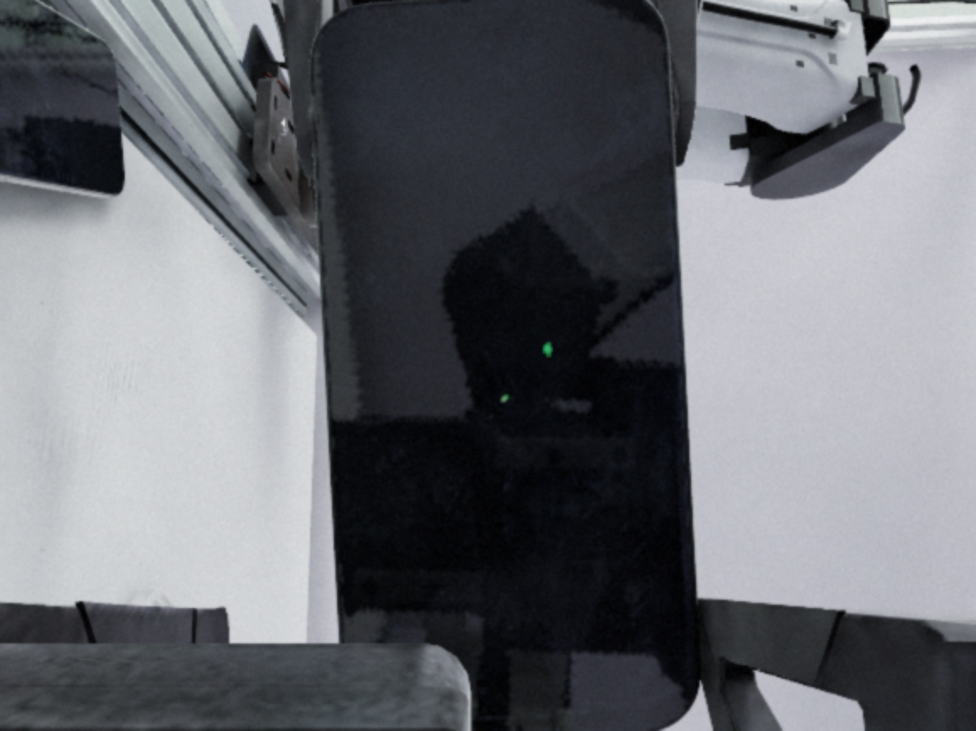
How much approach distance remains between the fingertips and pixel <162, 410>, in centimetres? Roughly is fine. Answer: 23 centimetres
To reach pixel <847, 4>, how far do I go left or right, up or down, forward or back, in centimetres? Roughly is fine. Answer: 21 centimetres to the right, 24 centimetres up, 25 centimetres forward
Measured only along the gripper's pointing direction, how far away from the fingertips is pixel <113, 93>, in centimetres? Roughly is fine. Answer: 18 centimetres
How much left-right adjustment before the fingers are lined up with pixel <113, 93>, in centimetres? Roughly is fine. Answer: 17 centimetres to the left
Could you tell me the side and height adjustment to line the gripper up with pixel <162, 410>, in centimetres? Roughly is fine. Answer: 17 centimetres to the left, 2 centimetres up
